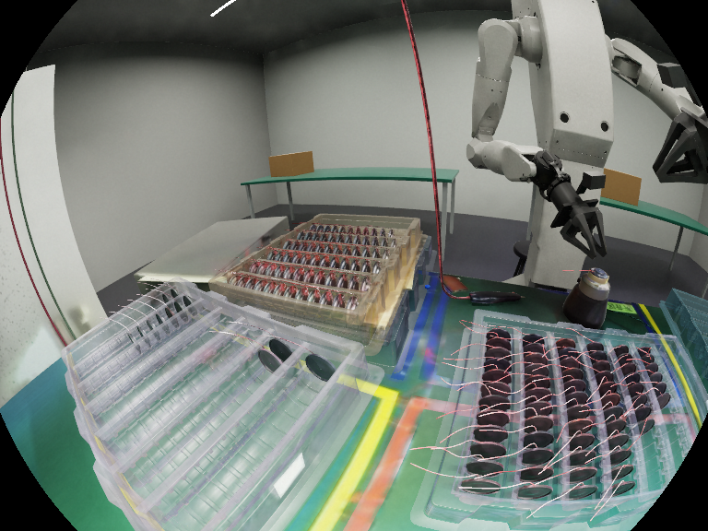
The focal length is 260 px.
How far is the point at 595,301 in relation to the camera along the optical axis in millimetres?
322

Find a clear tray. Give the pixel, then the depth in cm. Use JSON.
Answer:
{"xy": [405, 324], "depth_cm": 38.4}

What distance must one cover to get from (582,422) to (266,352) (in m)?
0.361

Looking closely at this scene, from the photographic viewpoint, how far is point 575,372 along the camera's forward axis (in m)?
0.234

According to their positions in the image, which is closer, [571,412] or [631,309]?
[571,412]

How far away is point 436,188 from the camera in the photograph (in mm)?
339

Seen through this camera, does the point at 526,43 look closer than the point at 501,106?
Yes

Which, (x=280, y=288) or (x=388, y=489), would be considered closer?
(x=388, y=489)

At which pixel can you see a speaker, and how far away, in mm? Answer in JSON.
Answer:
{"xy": [324, 371], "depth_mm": 264}

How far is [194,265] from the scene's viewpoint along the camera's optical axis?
504 millimetres

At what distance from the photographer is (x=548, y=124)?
0.493m

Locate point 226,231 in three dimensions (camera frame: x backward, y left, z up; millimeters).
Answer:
(-708, 374, 98)

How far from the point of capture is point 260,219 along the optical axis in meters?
0.788

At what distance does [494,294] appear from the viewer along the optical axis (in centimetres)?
44.8

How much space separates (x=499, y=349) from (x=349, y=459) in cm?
22.6

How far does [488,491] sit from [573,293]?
0.383 m

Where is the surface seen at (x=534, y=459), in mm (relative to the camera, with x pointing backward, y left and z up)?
(-169, -180, -194)

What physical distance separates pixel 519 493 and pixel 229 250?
65.8 centimetres

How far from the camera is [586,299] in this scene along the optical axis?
1.097ft
